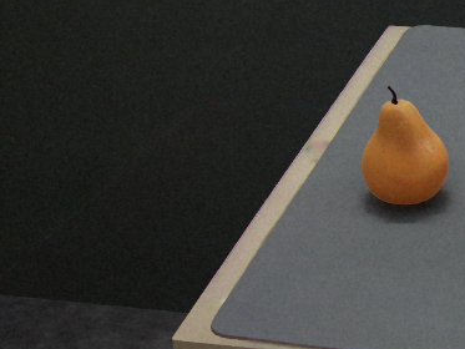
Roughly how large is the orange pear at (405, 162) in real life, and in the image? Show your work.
True size ≈ 7.6 cm
Opposite edges: (390, 203), (422, 117)
Size in the image = √((422 − 390)² + (203 − 117)²) = 92 px
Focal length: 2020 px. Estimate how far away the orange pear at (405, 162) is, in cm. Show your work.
Distance = focal length × true size ÷ size in the image = 2020 × 7.6 ÷ 92 = 166.9 cm
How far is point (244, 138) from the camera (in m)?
2.903
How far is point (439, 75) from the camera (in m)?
1.923
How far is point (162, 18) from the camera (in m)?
2.849
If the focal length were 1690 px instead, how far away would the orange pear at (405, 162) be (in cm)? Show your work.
Distance = focal length × true size ÷ size in the image = 1690 × 7.6 ÷ 92 = 139.6 cm
